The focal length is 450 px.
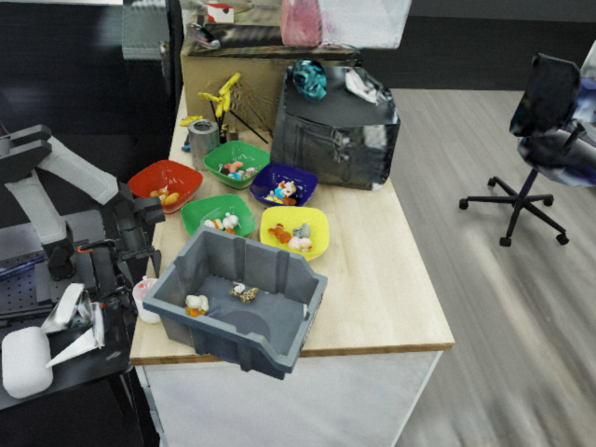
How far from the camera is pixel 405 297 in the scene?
1.266 meters

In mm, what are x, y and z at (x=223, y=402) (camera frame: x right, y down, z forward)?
(-216, 523, 1326)

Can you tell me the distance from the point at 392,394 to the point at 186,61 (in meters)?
1.317

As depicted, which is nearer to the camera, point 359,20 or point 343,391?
point 343,391

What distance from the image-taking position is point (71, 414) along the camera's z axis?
1.835m

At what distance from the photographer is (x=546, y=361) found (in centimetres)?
216.4

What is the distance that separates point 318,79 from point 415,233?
5.009 feet

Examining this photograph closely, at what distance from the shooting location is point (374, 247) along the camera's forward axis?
140.5 cm

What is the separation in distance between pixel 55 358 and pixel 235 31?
1.344m

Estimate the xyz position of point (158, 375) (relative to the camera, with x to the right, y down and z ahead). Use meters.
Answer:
(-0.365, 0.399, 1.191)

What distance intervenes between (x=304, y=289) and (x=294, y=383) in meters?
0.306

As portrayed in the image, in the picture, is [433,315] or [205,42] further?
[205,42]

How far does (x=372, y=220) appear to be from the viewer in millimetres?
1498

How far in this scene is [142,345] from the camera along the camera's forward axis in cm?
110.2

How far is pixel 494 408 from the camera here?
197.5 cm

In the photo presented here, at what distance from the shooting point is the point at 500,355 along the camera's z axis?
217.4cm

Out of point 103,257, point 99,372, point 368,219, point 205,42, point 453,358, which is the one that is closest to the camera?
point 99,372
